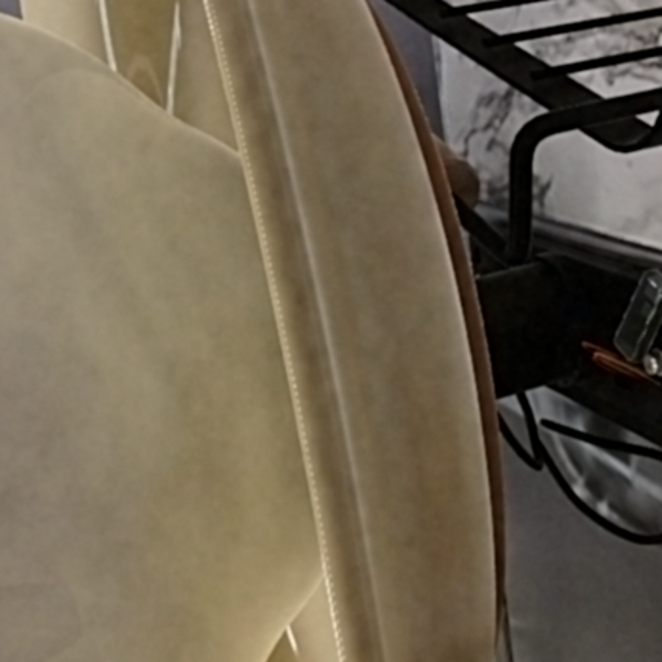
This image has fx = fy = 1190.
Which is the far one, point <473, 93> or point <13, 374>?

point <473, 93>

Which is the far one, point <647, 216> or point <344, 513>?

point <647, 216>

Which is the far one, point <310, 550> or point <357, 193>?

point <310, 550>

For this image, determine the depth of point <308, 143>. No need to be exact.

9 centimetres

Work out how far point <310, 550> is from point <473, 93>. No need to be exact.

56 centimetres

